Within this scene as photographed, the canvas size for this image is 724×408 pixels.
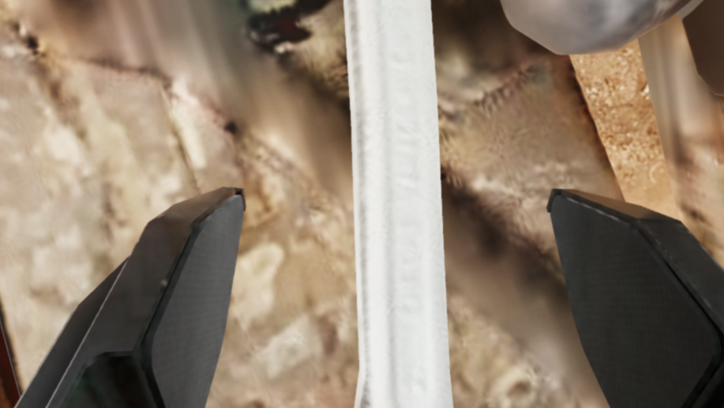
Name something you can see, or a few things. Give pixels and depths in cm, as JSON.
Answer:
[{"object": "steel double ended wrench", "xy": [382, 129], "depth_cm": 12.2}]

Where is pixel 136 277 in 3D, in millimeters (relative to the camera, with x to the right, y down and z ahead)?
(-31, 10, 67)

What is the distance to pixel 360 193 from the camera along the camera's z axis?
0.121m

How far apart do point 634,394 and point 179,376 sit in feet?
0.220

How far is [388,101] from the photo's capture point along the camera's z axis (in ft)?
0.401

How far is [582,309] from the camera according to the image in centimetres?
9.3

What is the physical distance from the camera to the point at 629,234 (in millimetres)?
78

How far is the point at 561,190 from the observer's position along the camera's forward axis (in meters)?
0.107

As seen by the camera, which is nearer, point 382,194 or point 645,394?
point 645,394

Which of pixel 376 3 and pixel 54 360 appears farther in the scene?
pixel 376 3

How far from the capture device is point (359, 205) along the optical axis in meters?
0.121

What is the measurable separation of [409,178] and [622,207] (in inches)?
1.89

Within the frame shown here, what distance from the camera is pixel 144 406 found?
63 mm

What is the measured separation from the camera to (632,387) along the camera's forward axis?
0.076 metres

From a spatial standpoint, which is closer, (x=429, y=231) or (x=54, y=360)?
(x=54, y=360)

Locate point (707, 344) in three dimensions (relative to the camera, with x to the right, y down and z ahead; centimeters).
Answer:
(4.2, 1.7, 6.1)

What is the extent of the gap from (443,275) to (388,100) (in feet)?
0.145
